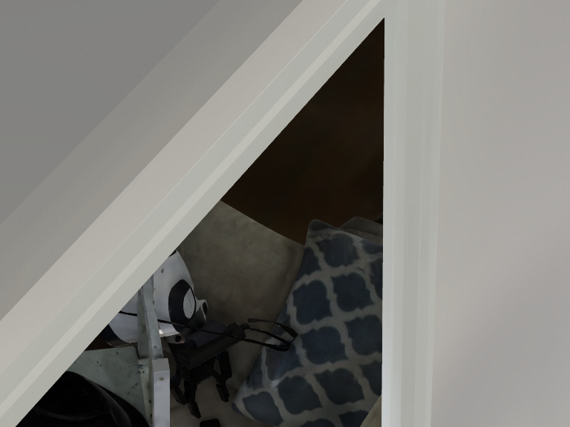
Operator: How far from the camera would you say the spot at <196, 365> is?
Robot: 4.15 meters.
Operator: Estimate the camera's range to the spot at <251, 381>.
Robot: 4.25 meters.
Operator: Tell me the distance from the viewpoint to the spot at <306, 353>.
Robot: 4.19 meters.
